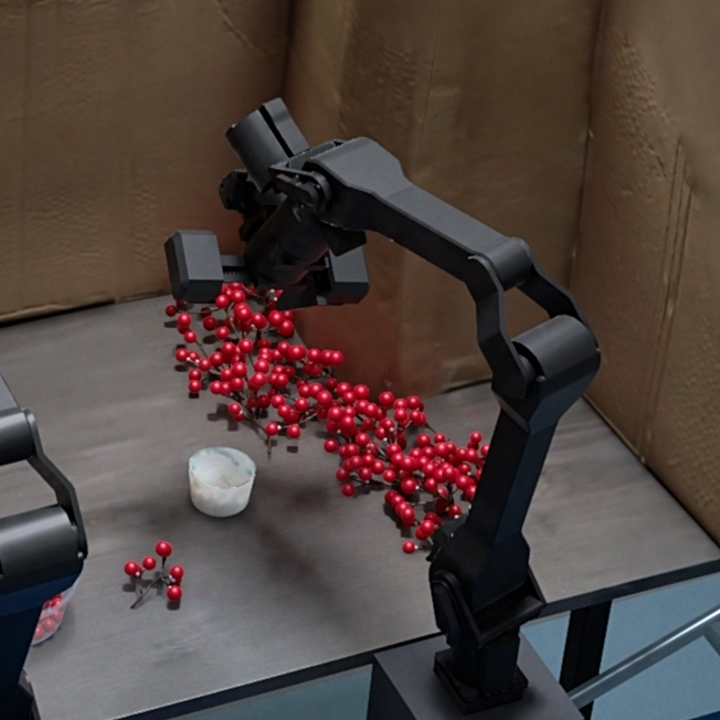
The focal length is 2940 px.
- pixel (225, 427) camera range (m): 2.87
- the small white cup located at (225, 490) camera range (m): 2.74
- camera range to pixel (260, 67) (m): 2.93
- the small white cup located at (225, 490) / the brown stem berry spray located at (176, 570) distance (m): 0.11
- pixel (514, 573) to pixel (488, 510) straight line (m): 0.09
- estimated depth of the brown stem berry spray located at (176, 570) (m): 2.66
